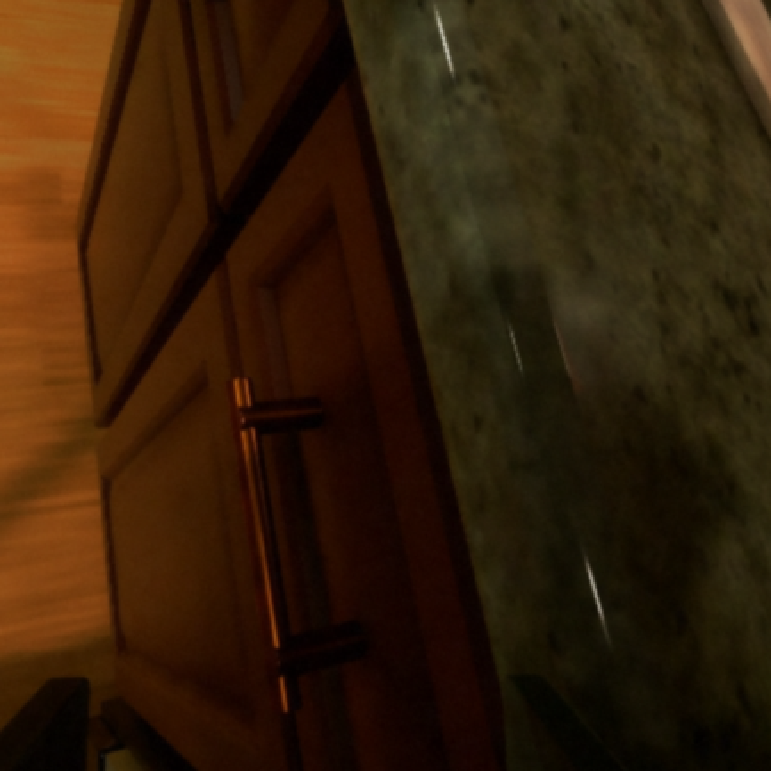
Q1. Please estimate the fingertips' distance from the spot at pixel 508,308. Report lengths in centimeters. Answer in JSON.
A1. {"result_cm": 8.4}

